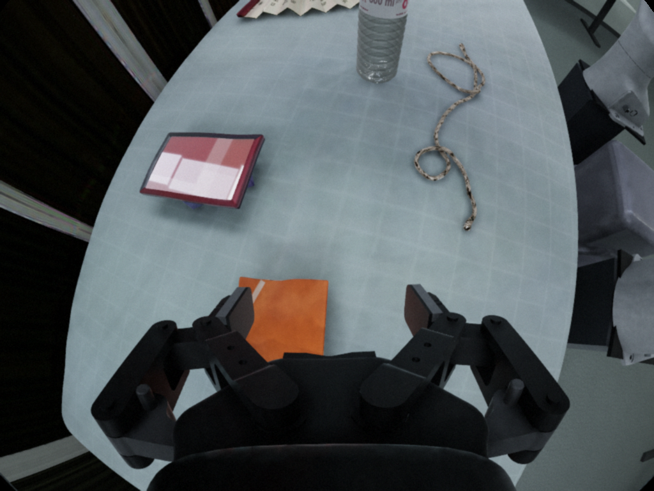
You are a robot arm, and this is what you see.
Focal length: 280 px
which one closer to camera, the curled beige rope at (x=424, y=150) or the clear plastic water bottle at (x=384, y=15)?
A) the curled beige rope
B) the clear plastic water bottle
B) the clear plastic water bottle
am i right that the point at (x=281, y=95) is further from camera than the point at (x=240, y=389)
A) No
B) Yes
B) Yes
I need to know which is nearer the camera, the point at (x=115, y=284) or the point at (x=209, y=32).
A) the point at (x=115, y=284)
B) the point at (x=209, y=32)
A) the point at (x=115, y=284)
